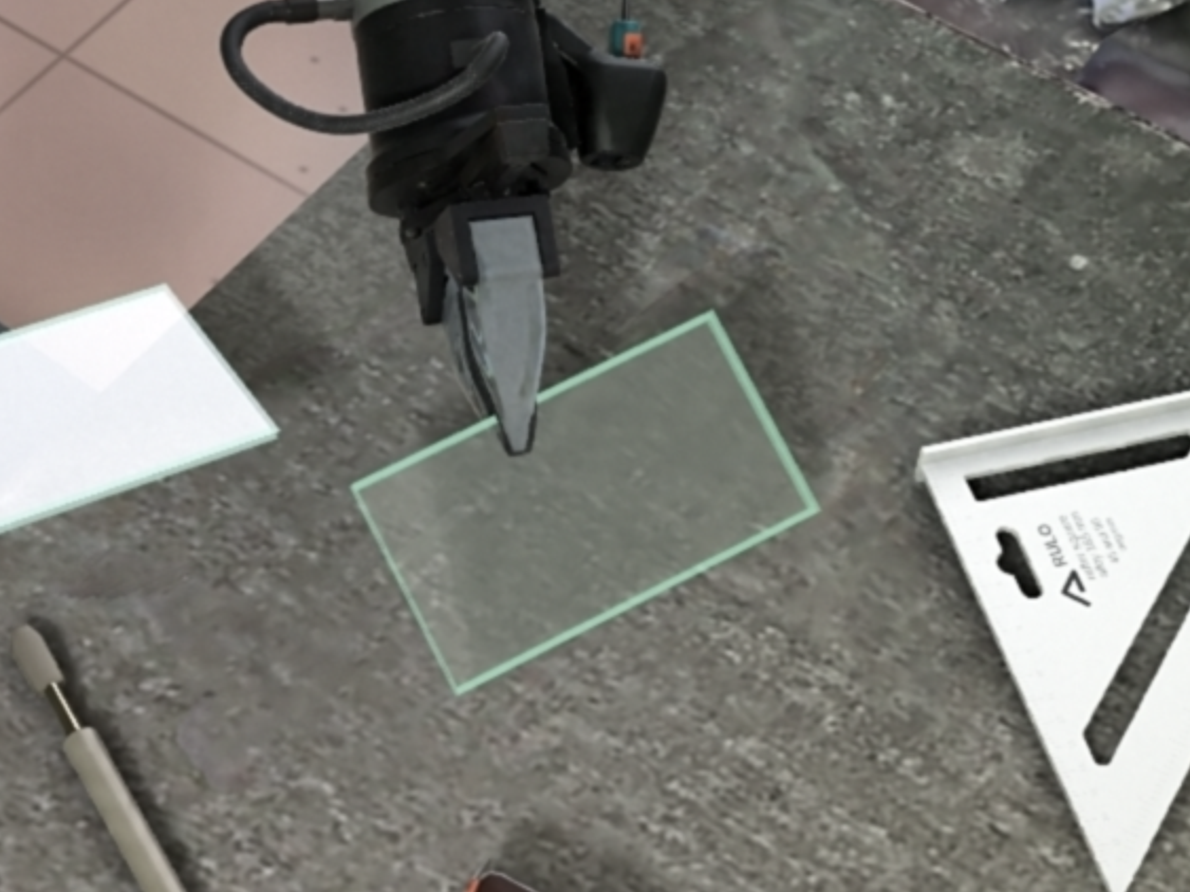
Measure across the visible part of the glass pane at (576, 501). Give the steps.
True size ~ 16.0 cm
Endpoints: (401, 591), (764, 406)
Size in the image = sqrt((764 - 401)**2 + (591 - 406)**2) = 407 px
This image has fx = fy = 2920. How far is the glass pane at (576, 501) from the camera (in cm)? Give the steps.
Depth = focal length * true size / size in the image = 2920 * 16.0 / 407 = 114.8 cm
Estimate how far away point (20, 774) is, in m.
1.077
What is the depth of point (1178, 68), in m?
2.236
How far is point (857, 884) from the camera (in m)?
1.025
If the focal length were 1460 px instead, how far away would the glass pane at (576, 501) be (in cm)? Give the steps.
Depth = focal length * true size / size in the image = 1460 * 16.0 / 407 = 57.4 cm
